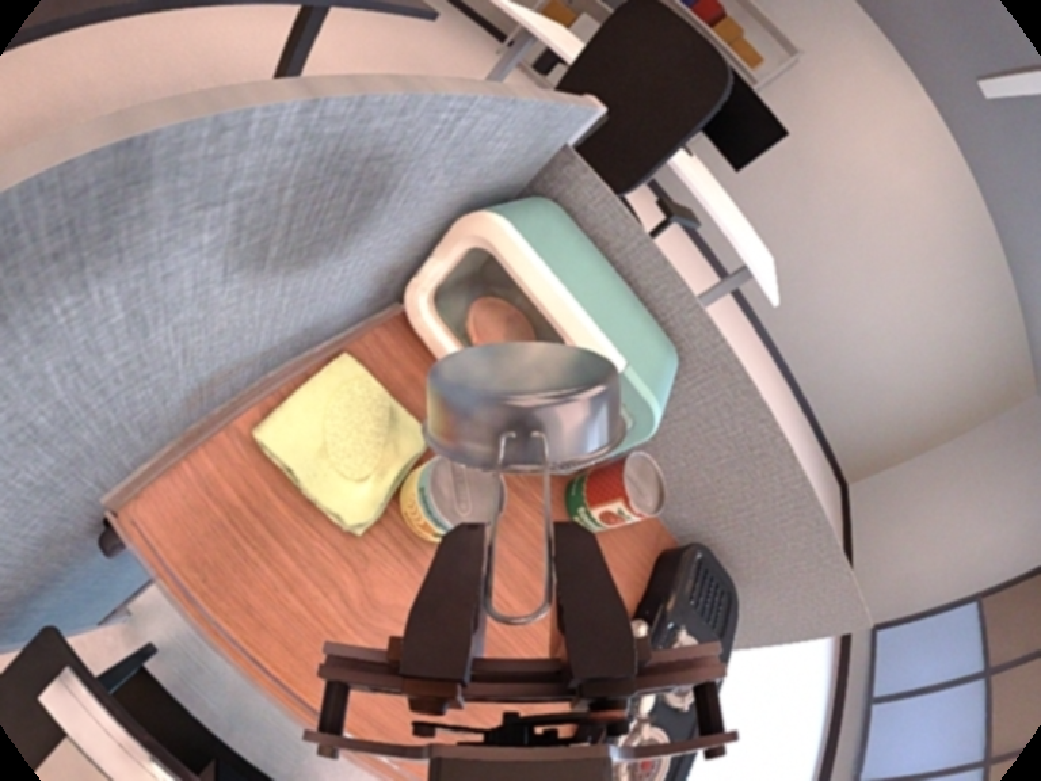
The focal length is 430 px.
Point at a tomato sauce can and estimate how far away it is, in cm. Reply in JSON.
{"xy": [602, 486], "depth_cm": 38.6}
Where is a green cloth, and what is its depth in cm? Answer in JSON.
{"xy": [355, 476], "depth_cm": 29.7}
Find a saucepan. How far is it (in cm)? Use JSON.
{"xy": [536, 407], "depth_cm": 15.4}
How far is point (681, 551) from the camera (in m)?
0.451
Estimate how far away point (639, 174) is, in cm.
101.5
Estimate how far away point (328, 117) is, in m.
0.119
